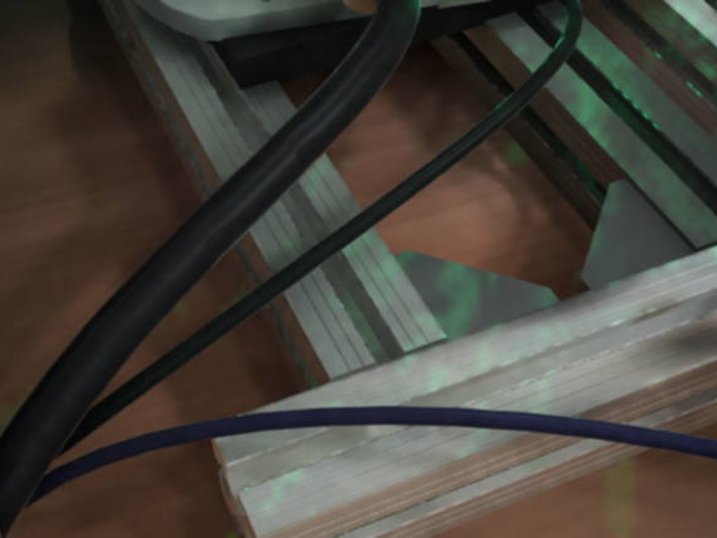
How much distance separates the camera from pixel (147,282)? Tell me briefly.

0.30m, roughly.

How much distance separates the camera from the thin cord at pixel (441,160)? Tell me briefly.

0.33m, roughly.

How much distance separates the camera from the thick cord at pixel (158,273)? Tell me briefly.

0.30m, roughly.

How much distance separates the camera from pixel (173,269)? Tell me briefly.

0.30m, roughly.

How much distance separates the camera from pixel (496,209)? Tell me briefly.

0.41m, roughly.

